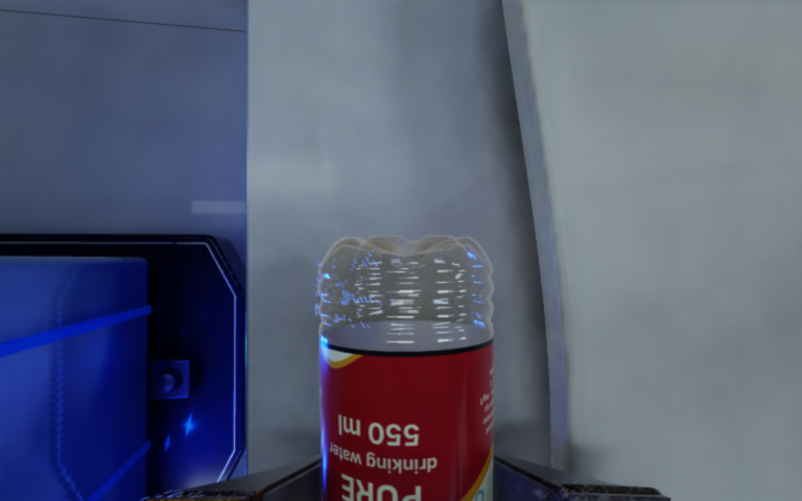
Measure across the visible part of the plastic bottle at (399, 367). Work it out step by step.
Real size ≈ 5.9 cm
Edges: (319, 367), (493, 367)
Size in the image = 493 - 319 = 174 px
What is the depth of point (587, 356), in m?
0.159
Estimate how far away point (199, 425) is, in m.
0.739
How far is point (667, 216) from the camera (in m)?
0.165
